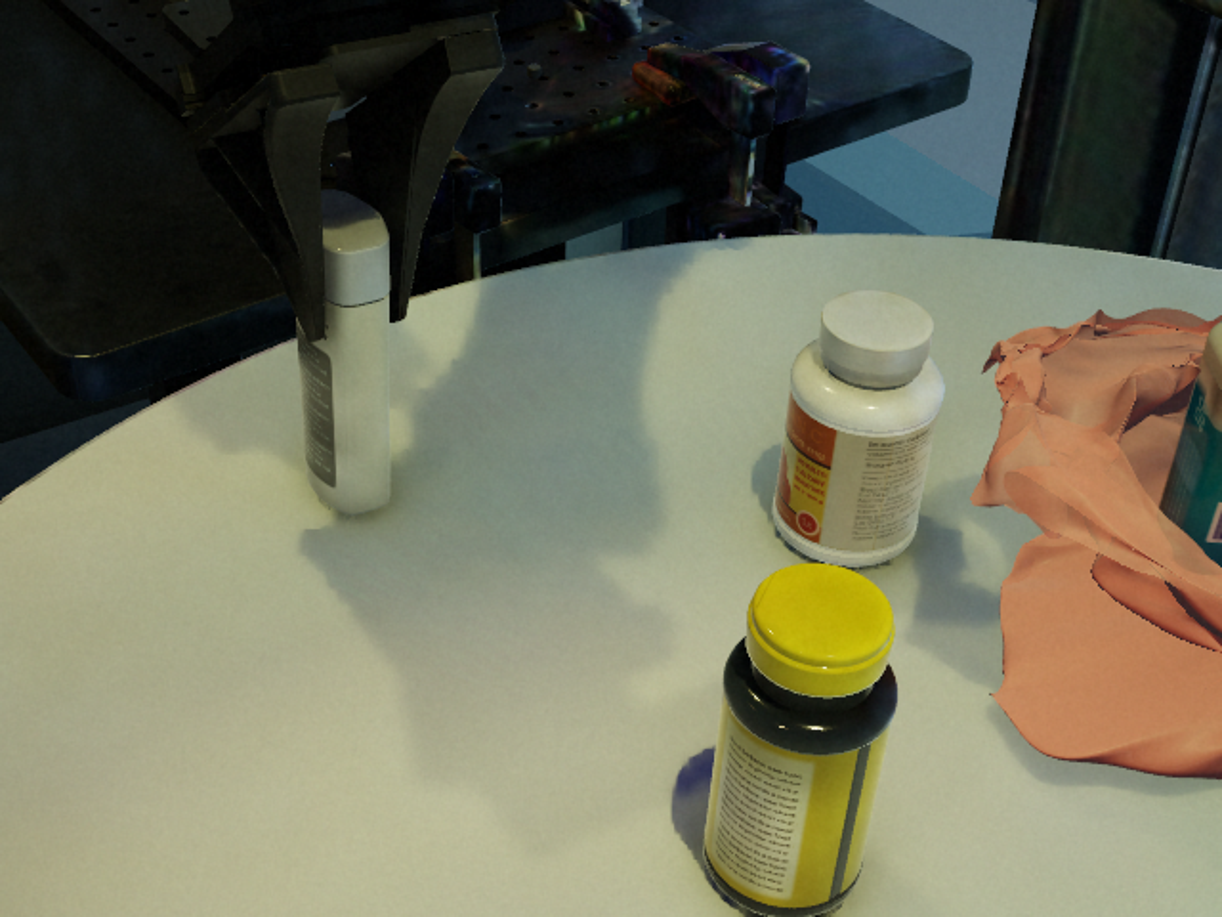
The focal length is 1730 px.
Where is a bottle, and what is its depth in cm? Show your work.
Position in the image: (854, 451)
Edges: (783, 445), (927, 467)
Size in the image = √((927 − 783)² + (467 − 445)²) = 146 px
Physical size ≈ 5.4 cm
Depth = focal length × physical size ÷ size in the image = 1730 × 5.4 ÷ 146 = 64.0 cm
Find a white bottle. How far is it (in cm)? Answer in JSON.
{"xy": [329, 363], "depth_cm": 62.6}
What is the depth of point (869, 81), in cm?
105.5
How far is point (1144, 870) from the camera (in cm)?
54.9
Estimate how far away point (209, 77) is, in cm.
57.9
